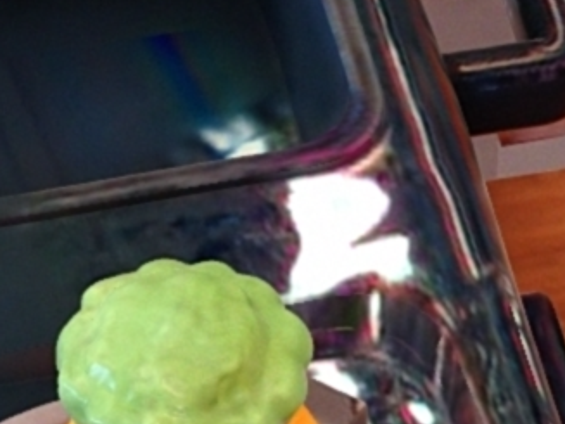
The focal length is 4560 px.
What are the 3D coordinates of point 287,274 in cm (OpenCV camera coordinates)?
(0.1, 0.9, 64.0)

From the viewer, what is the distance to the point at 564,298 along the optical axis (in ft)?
2.288

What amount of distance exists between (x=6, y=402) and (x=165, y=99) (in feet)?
0.300

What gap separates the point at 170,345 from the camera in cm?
56.0

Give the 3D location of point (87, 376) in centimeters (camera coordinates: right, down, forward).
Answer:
(-2.4, 2.0, 56.2)

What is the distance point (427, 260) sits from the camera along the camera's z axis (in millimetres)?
642

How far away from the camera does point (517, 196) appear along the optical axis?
71.2cm

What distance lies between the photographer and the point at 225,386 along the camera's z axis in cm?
56.0

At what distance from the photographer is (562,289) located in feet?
2.292

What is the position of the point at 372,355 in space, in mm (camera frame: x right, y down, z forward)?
(12, 20, 635)

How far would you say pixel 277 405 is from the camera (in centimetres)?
56.3

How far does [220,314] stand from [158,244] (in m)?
0.081

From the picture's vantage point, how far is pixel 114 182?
2.133 feet

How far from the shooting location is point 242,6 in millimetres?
721
